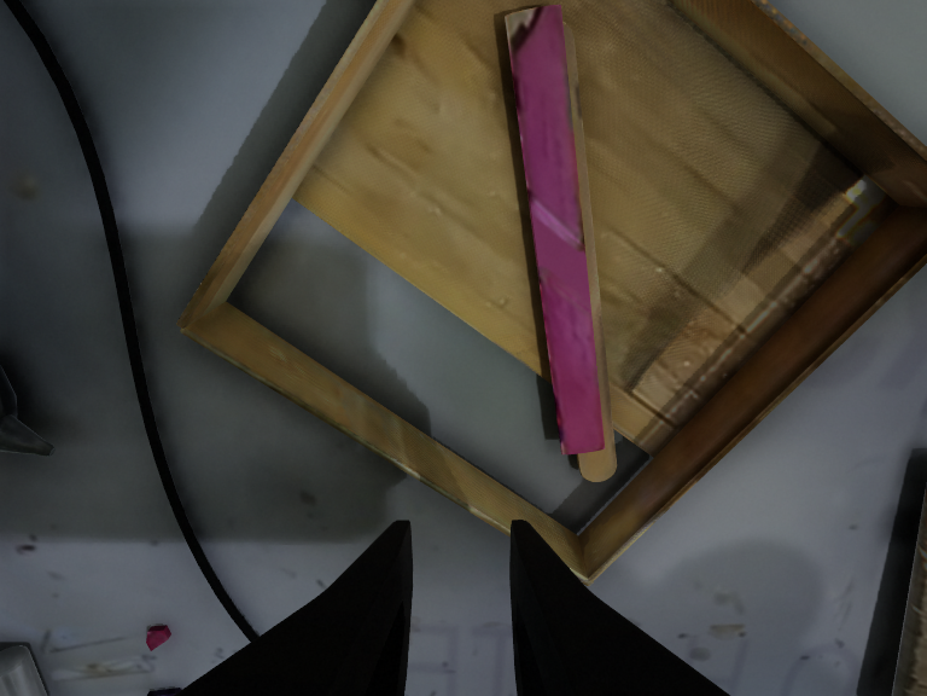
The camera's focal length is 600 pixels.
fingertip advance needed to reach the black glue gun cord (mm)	37
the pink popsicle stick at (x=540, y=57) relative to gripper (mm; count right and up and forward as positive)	14, 87, 31
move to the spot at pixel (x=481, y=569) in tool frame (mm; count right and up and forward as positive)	5, -39, 37
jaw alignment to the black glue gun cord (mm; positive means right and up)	-78, 76
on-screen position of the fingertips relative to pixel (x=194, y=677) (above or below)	above
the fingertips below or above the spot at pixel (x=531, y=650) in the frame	above
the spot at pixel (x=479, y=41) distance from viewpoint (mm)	114
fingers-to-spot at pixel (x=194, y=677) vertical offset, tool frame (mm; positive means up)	-81
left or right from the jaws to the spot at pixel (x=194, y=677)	left
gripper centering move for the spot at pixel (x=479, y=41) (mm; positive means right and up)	3, 90
